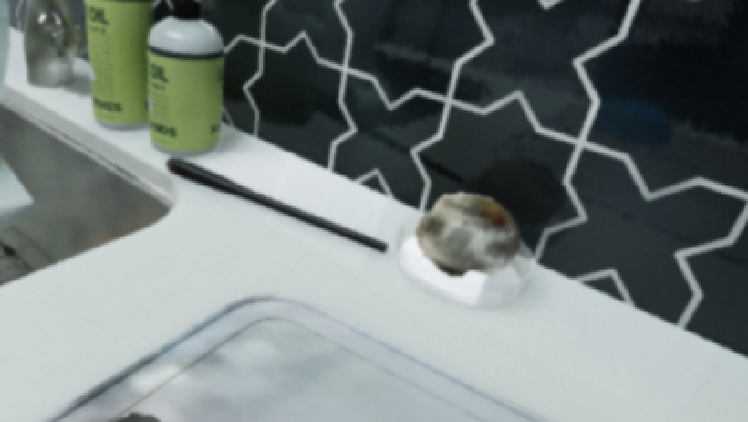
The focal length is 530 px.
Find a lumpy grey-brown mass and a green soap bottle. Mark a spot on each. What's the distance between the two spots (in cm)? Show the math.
Lumpy grey-brown mass: pixel (480, 225), depth ≈ 37.5 cm
Green soap bottle: pixel (179, 125), depth ≈ 51.0 cm
Gap in the image plane ≈ 26.3 cm
Depth gap = 51.0 − 37.5 = 13.5 cm
Total distance = √(gap in the image plane² + depth gap²) = √(26.3² + 13.5²) = 29.6 cm
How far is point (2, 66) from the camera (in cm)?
40.2
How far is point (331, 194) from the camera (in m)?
0.502
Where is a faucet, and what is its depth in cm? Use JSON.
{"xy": [42, 50], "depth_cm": 61.0}
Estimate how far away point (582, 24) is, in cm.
36.6
